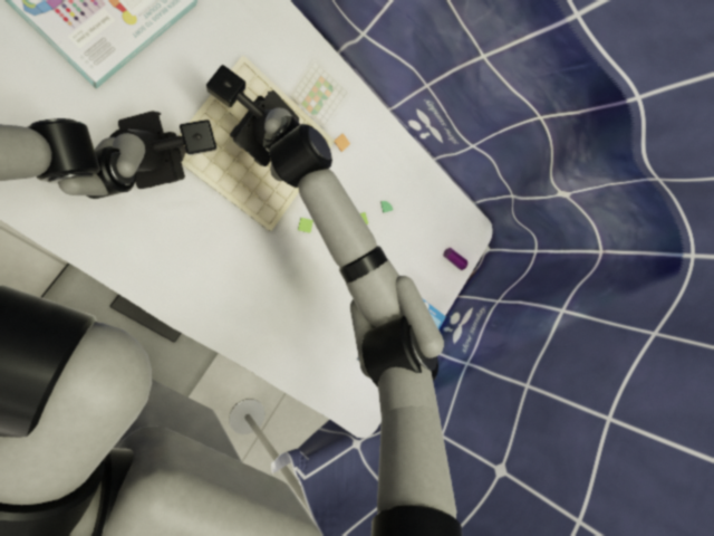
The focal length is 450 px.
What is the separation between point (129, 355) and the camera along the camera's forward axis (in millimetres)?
300

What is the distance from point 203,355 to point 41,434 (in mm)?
1109

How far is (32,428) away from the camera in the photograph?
26.8 cm

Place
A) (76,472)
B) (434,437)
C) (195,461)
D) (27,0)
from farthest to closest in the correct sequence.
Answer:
(27,0) > (434,437) > (195,461) > (76,472)

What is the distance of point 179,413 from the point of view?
60.0 cm

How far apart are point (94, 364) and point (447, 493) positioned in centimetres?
34.0

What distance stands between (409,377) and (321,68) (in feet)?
2.069

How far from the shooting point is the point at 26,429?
266 mm

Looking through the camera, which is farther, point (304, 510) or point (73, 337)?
point (304, 510)

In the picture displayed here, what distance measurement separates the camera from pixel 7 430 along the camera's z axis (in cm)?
26.6

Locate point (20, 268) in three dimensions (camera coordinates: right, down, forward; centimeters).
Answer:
(-95.0, 0.2, 126.8)

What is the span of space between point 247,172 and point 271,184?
0.050 m

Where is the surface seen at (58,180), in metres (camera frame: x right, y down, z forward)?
(-0.333, -0.098, 0.502)

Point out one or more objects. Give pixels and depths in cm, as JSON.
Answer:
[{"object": "pattern card", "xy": [321, 102], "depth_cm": 87.1}]

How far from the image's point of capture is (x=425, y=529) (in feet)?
1.312

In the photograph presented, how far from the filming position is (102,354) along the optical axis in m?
0.285

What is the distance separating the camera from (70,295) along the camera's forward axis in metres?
1.162

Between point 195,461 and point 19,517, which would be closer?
point 19,517
